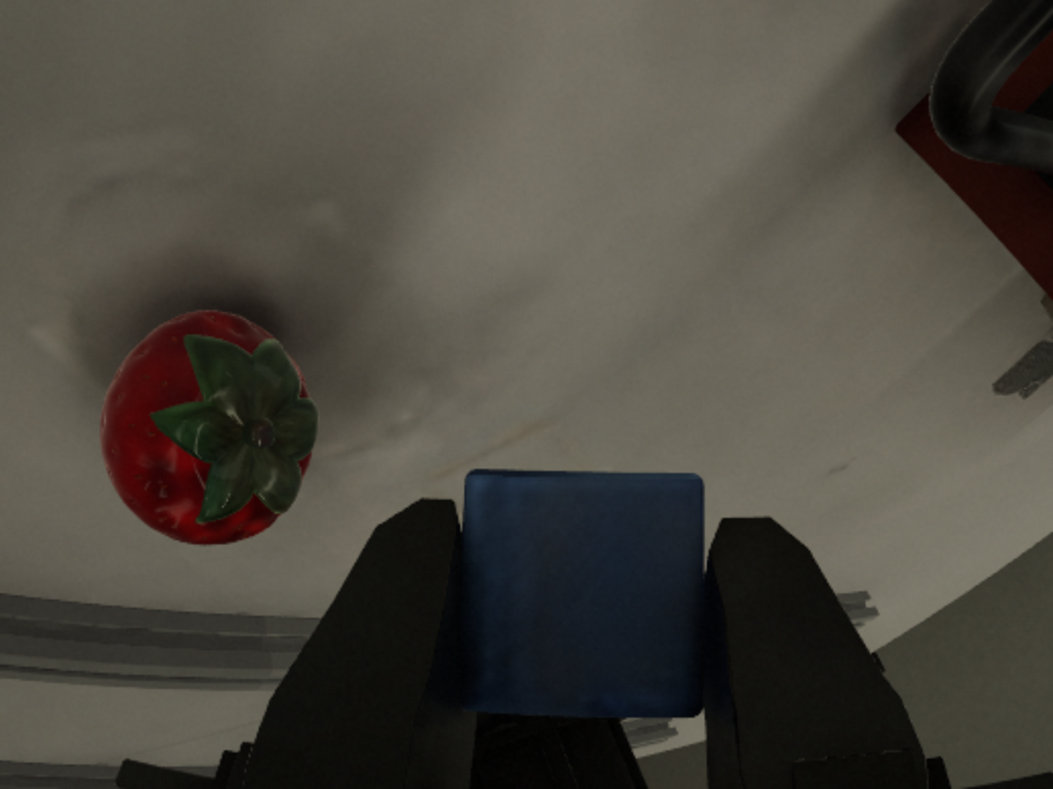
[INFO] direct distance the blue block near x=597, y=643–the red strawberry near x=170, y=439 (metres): 0.07
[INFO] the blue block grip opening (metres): 0.03
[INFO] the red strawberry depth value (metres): 0.11
